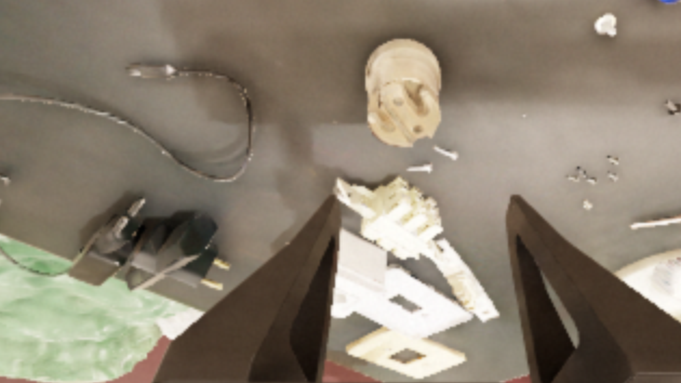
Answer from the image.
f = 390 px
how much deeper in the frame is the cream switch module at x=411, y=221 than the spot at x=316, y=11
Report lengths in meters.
0.059 m
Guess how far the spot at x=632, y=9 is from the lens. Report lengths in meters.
0.164 m
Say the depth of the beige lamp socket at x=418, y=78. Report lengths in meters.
0.172 m
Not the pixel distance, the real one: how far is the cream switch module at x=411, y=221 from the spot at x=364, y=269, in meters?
0.067 m
